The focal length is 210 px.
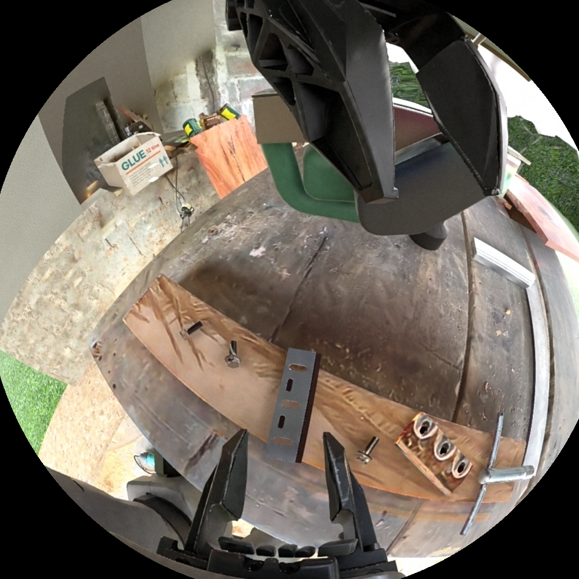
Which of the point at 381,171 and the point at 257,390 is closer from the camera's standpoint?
the point at 381,171

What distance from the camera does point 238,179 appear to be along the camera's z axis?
121.6cm

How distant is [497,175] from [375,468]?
0.160 m

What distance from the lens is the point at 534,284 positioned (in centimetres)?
18.3

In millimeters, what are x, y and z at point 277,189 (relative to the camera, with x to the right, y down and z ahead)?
(-13, -104, 206)

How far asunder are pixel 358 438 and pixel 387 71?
160 mm

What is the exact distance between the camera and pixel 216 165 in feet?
3.454

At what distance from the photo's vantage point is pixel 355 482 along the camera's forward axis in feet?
0.217

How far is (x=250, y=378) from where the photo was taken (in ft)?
0.448

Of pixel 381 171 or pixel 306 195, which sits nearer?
pixel 381 171

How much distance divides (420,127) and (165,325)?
25.0 cm

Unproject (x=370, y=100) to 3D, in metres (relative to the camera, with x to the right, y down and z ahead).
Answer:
(0.011, -0.026, 0.020)

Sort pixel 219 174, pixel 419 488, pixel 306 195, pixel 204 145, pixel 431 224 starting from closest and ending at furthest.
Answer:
pixel 419 488 → pixel 431 224 → pixel 306 195 → pixel 204 145 → pixel 219 174

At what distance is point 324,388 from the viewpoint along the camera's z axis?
131 mm

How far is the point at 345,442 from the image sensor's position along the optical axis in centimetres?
10.9

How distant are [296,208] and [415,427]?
227 mm

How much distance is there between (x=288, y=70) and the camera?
26 mm
